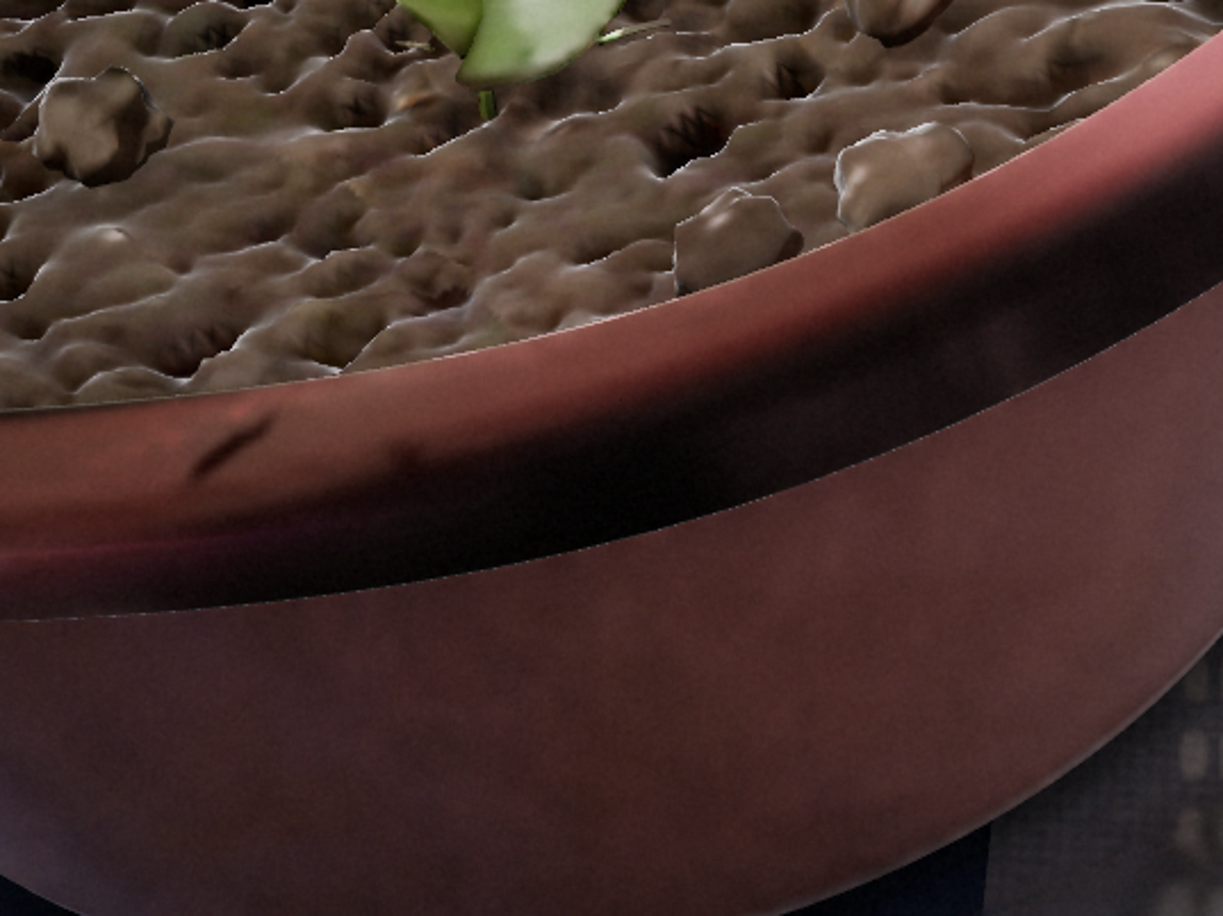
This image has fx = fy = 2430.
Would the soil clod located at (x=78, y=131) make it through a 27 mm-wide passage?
Yes.

